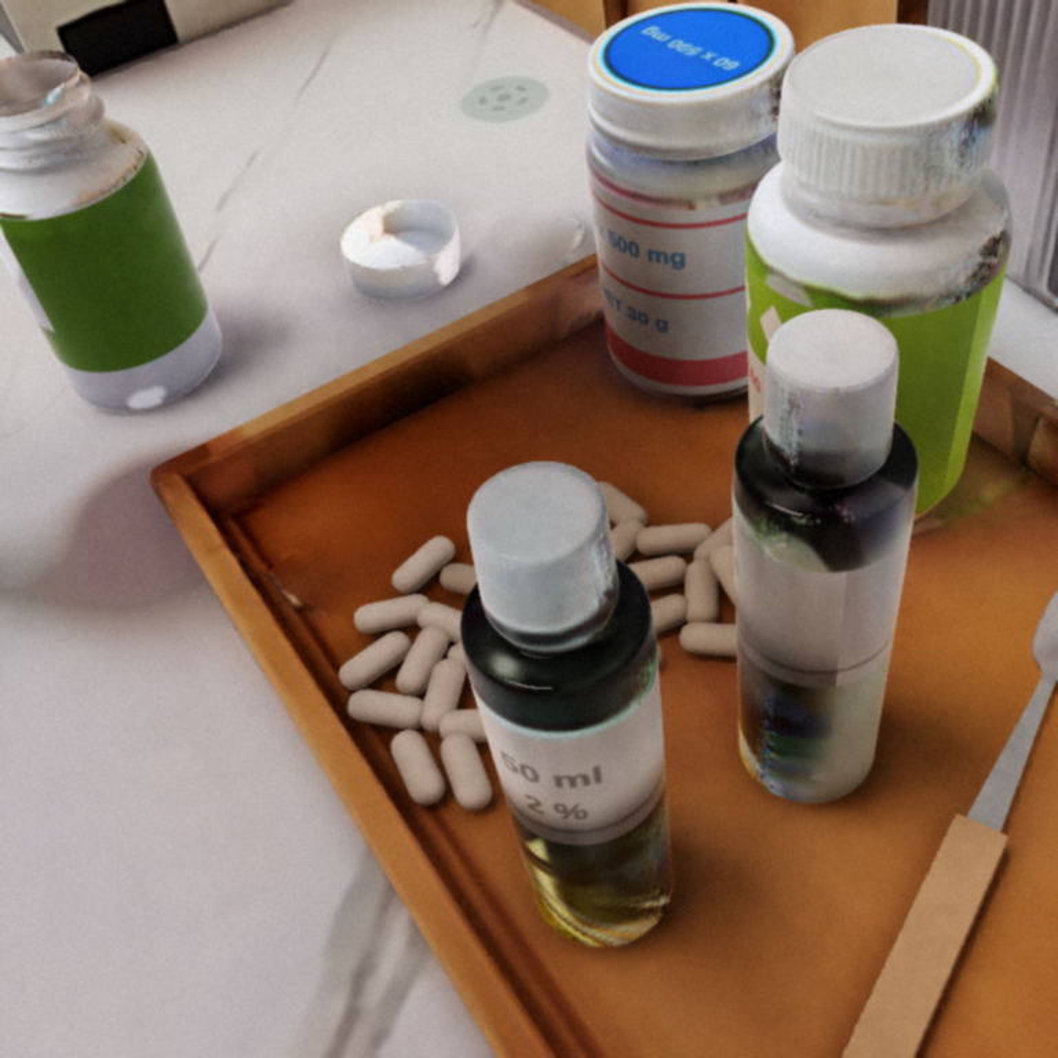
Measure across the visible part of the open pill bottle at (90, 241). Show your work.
Actual span: about 10.2 cm
Edge pixels: (19, 53), (153, 406)
Span in the image = sqrt((153 - 19)^2 + (406 - 53)^2) = 378 px
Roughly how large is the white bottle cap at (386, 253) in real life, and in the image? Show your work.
Actual span: about 3.8 cm
Edge pixels: (344, 262), (459, 239)
Span in the image = sqrt((459 - 344)^2 + (262 - 239)^2) = 117 px
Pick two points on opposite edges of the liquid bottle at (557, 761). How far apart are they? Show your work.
Actual span: about 2.7 cm
Edge pixels: (497, 772), (663, 742)
Span in the image = sqrt((663 - 497)^2 + (772 - 742)^2) = 169 px
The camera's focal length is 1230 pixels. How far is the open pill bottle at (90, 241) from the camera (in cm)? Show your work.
Depth = focal length * actual span / span in the image = 1230 * 10.2 / 378 = 33.2 cm
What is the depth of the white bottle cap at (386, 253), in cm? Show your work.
Depth = focal length * actual span / span in the image = 1230 * 3.8 / 117 = 39.9 cm
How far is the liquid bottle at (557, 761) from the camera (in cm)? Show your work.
Depth = focal length * actual span / span in the image = 1230 * 2.7 / 169 = 19.7 cm
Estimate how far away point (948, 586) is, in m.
0.283
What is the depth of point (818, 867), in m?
0.241
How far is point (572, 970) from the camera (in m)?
0.233
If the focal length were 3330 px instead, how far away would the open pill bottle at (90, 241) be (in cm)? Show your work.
Depth = focal length * actual span / span in the image = 3330 * 10.2 / 378 = 89.9 cm
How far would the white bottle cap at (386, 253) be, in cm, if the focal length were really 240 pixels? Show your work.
Depth = focal length * actual span / span in the image = 240 * 3.8 / 117 = 7.8 cm
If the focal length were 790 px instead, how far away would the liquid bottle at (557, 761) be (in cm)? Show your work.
Depth = focal length * actual span / span in the image = 790 * 2.7 / 169 = 12.6 cm
